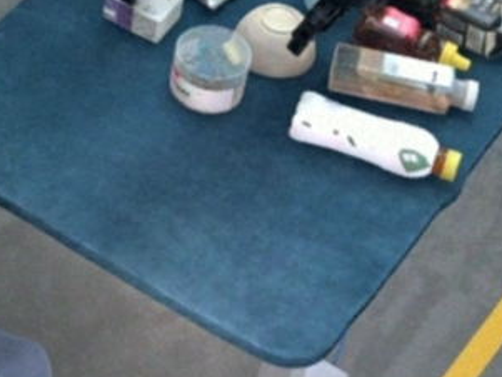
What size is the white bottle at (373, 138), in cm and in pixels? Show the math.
Actual span ≈ 20.2 cm
Edges: (297, 113), (445, 163)
Apparent span = √((445 - 297)² + (163 - 113)²) = 156 px
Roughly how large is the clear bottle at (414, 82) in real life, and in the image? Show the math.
Actual span ≈ 18.6 cm
Edges: (332, 65), (466, 94)
Apparent span = √((466 - 332)² + (94 - 65)²) = 137 px
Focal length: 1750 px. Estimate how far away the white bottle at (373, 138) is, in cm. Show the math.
Depth = focal length × actual span / apparent span = 1750 × 20.2 / 156 = 226.6 cm
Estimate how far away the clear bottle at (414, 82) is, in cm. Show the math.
Depth = focal length × actual span / apparent span = 1750 × 18.6 / 137 = 237.6 cm
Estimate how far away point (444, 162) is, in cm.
226.2
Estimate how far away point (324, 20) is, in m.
2.22
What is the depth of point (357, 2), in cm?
222.4
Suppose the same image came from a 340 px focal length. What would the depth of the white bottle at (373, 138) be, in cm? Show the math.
Depth = focal length × actual span / apparent span = 340 × 20.2 / 156 = 44.0 cm
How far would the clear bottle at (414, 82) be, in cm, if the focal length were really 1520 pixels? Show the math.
Depth = focal length × actual span / apparent span = 1520 × 18.6 / 137 = 206.4 cm
